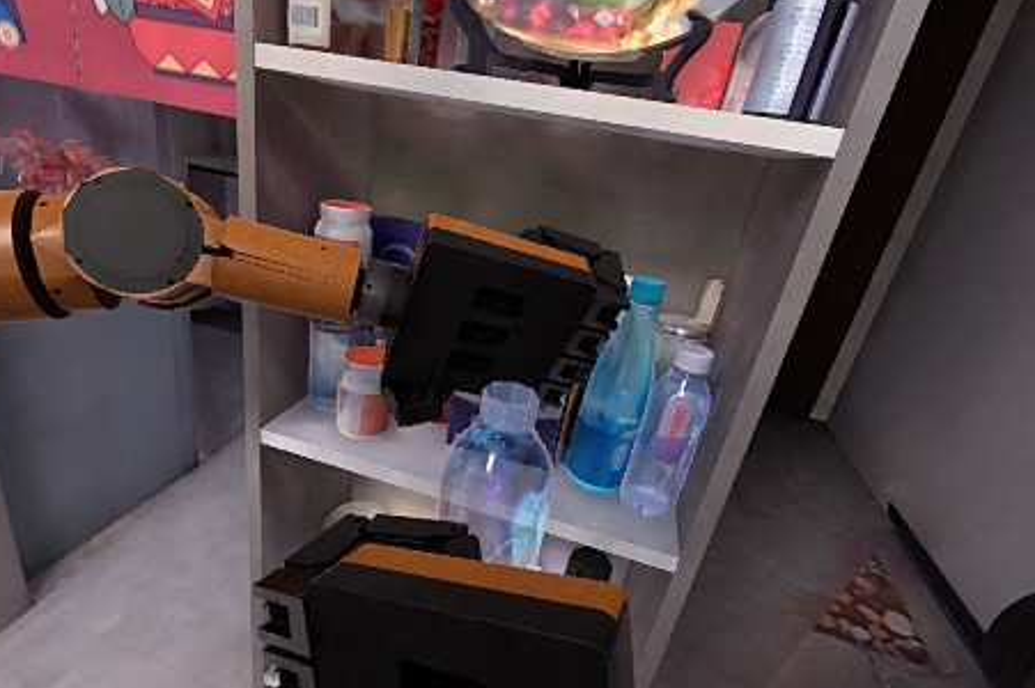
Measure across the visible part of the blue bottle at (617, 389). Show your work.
Actual size ≈ 19.8 cm
Opposite edges: (589, 490), (642, 305)
Apparent size = √((642 − 589)² + (490 − 305)²) = 192 px
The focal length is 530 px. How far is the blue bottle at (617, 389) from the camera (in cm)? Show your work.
Depth = focal length × actual size / apparent size = 530 × 19.8 / 192 = 54.7 cm
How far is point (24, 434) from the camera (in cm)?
122.4
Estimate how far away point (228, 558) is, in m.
1.483
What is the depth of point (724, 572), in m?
1.737
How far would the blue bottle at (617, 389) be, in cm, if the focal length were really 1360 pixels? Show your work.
Depth = focal length × actual size / apparent size = 1360 × 19.8 / 192 = 140.2 cm
